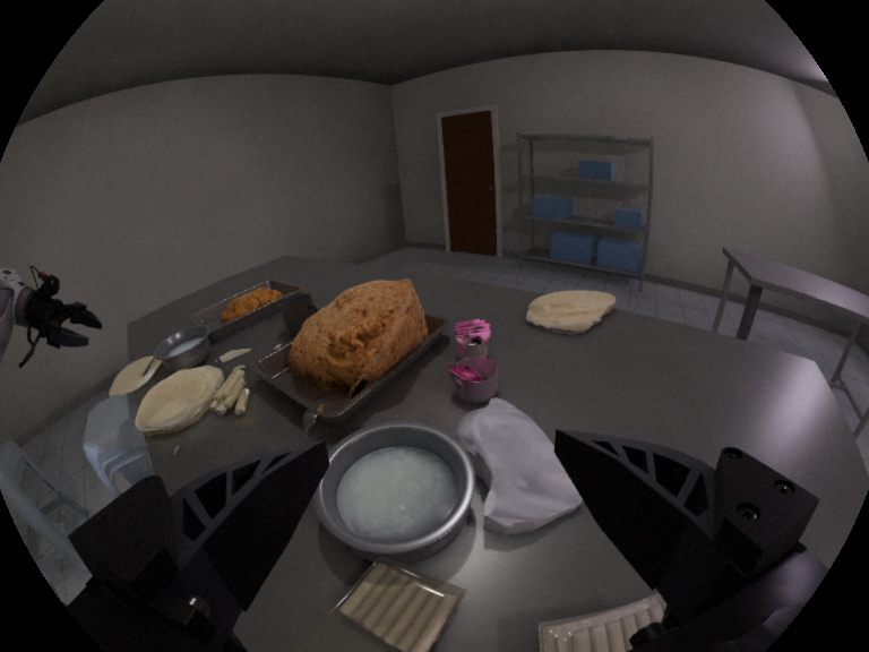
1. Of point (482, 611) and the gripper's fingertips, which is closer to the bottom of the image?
point (482, 611)
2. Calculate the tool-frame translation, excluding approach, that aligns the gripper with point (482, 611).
right: 4.6 cm, then down: 24.6 cm
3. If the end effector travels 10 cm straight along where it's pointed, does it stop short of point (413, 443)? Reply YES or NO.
YES
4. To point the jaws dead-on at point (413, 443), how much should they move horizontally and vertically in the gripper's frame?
left: 2.8 cm, then down: 13.9 cm
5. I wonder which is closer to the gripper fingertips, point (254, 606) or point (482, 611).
point (482, 611)
